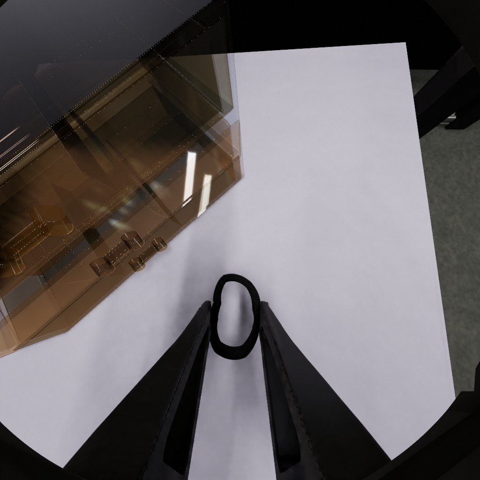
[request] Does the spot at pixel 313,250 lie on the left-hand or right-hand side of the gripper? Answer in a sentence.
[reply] The spot at pixel 313,250 is positioned to the gripper's right.
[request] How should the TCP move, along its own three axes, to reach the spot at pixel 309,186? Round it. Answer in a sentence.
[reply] The fingertips will meet the spot at pixel 309,186 after a gripper-frame move of 7 cm right, 7 cm up and 9 cm forward.
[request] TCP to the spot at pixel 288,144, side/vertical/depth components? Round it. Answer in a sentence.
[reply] Expressed in the hand's own frame, the displacement to the spot at pixel 288,144 is 6 cm right, 11 cm up and 12 cm forward.
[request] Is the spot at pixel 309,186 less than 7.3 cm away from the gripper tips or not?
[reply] no
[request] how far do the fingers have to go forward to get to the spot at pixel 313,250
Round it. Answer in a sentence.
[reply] The remaining forward travel before the fingers are even with the spot at pixel 313,250 is 5 cm.
